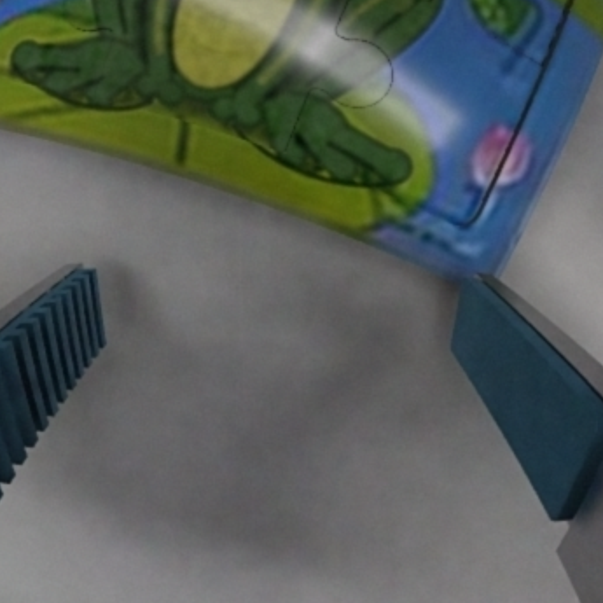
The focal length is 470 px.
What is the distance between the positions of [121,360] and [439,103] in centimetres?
9.5

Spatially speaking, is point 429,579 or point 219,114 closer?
point 219,114

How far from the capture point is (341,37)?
85 millimetres

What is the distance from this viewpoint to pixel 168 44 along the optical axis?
0.08m

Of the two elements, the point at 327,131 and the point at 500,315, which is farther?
the point at 327,131

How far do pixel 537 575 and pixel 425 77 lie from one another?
17.9 cm

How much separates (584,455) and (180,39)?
0.10 metres

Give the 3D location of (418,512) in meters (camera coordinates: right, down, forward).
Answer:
(0.037, 0.065, 0.134)

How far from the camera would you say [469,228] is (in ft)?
0.32

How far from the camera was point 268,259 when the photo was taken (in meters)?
0.11

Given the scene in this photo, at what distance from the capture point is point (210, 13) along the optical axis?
8.2cm

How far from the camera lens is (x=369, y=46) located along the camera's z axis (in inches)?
3.34

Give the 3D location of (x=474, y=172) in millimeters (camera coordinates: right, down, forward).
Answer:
(36, -28, 94)

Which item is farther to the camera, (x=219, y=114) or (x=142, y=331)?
(x=142, y=331)

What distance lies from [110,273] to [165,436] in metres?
0.05

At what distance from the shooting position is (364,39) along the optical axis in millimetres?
84

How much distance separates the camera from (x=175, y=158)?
0.09 m
